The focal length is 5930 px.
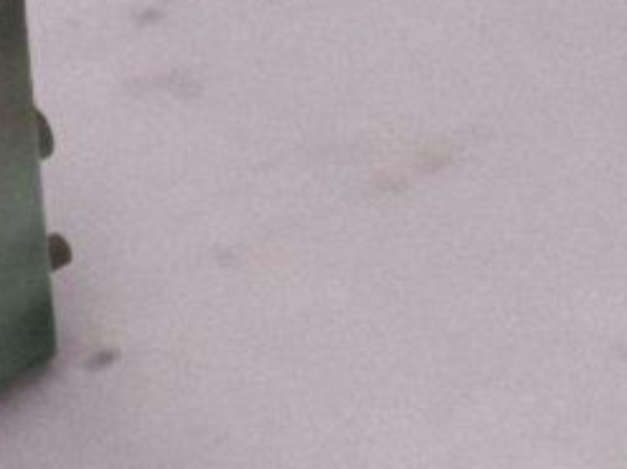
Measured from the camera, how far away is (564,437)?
56.58 inches

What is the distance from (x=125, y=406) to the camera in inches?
56.84

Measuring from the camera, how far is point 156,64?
1.553 metres

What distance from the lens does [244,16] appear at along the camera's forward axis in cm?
157.2

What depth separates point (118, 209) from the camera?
1.504 meters

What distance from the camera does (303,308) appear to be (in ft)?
4.835
